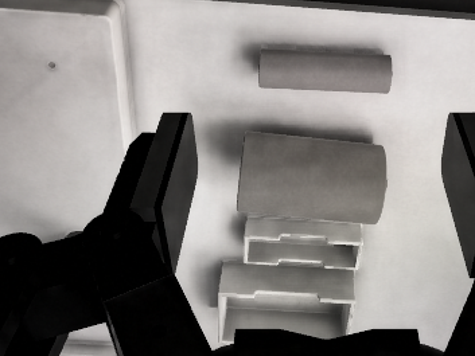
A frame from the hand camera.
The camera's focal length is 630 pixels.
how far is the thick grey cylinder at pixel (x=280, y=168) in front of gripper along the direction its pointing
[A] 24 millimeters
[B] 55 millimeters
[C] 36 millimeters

B

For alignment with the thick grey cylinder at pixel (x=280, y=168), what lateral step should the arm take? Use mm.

left: 14 millimeters

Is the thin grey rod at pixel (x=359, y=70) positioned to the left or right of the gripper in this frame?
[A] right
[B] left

A

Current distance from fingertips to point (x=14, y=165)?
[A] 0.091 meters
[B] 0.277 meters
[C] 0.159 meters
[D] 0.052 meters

C

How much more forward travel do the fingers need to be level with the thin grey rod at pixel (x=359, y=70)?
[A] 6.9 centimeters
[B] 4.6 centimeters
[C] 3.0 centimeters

A

